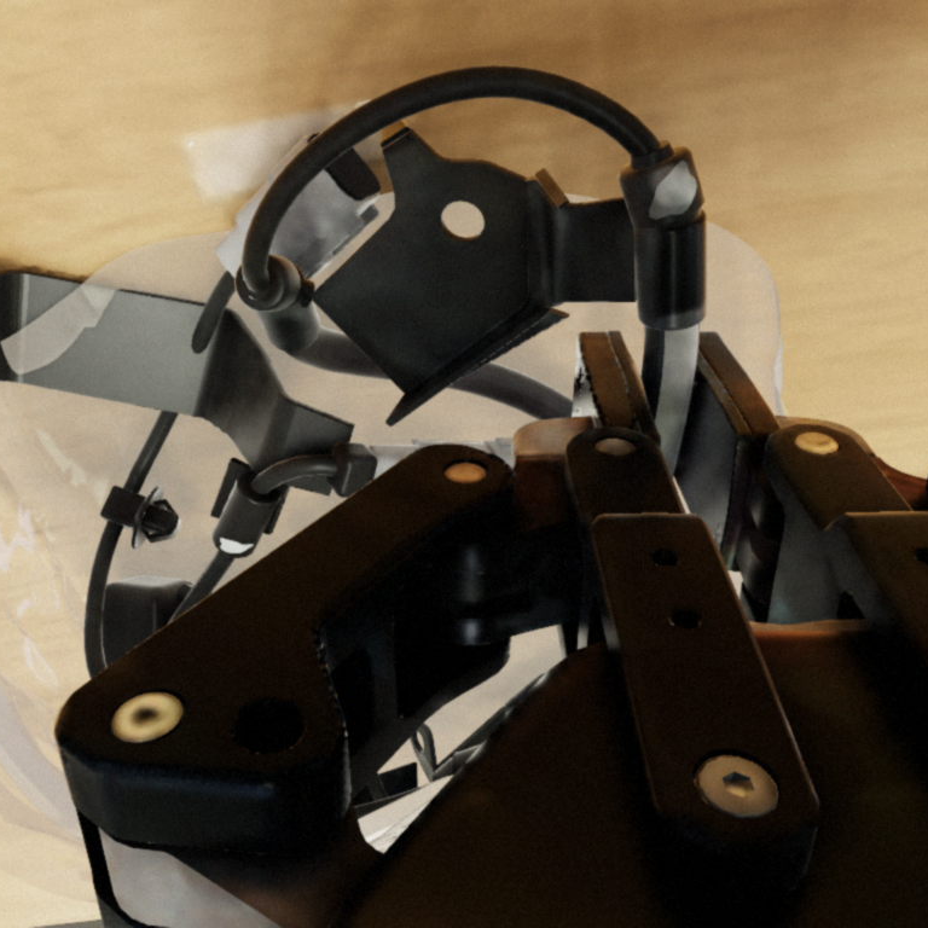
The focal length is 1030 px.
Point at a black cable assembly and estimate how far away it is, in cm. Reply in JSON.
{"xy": [456, 303], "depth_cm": 16.9}
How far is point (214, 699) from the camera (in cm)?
8.4
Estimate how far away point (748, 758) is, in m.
0.075
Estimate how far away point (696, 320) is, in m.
0.141
